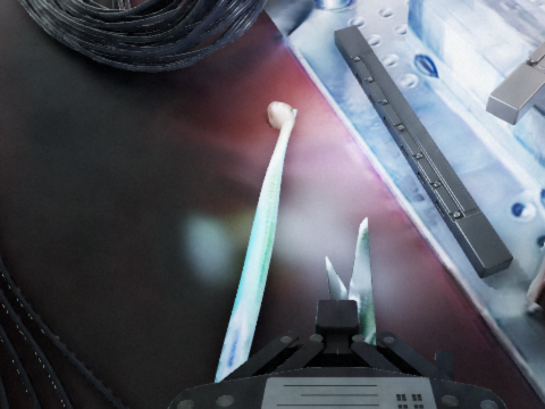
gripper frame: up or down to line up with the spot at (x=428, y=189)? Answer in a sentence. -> To aim directly at the spot at (x=428, y=189), the end effector must shift, in its own frame, up.
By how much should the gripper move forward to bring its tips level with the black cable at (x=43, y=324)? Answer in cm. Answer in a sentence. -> The approach-axis offset between the TCP and the black cable at (x=43, y=324) is 5.1 centimetres.
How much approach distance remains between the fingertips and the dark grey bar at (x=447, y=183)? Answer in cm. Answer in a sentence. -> The approach-axis offset between the TCP and the dark grey bar at (x=447, y=183) is 11.0 centimetres.
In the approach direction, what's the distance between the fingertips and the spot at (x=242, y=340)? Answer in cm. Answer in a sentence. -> Only counting the approach direction, the spot at (x=242, y=340) is forward of the fingertip plane by 3.2 centimetres.
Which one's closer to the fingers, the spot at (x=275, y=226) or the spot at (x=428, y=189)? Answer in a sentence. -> Of the spot at (x=275, y=226) and the spot at (x=428, y=189), the one the claw is nearest to is the spot at (x=275, y=226).
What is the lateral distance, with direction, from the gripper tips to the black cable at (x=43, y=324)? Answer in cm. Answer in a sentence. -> Measured sideways from the fingers, the position of the black cable at (x=43, y=324) is 14.8 centimetres to the left.
